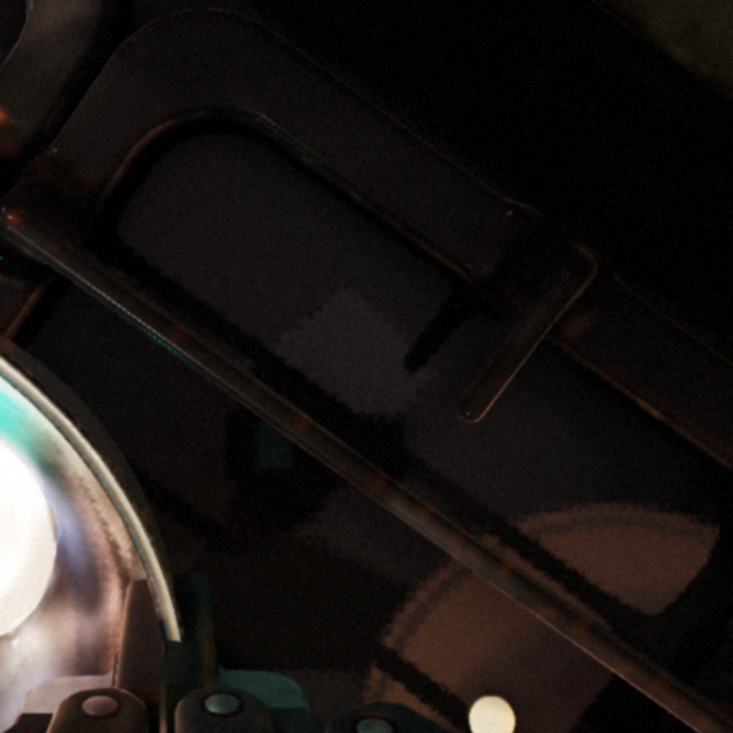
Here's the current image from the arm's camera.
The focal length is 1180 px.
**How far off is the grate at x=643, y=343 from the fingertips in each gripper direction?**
10.1 cm to the right; 3.0 cm up; 7.4 cm forward

